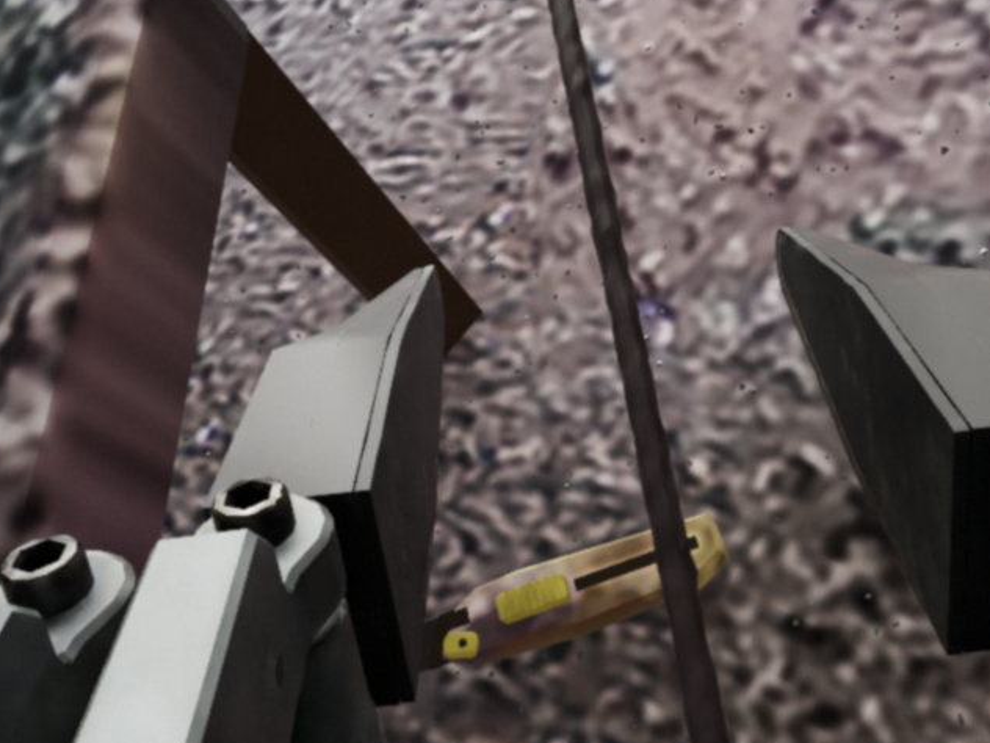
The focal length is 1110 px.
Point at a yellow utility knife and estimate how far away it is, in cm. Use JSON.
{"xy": [555, 593], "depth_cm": 38.0}
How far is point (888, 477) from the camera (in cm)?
9.7
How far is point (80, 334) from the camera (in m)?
0.20
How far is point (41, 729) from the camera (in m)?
0.06
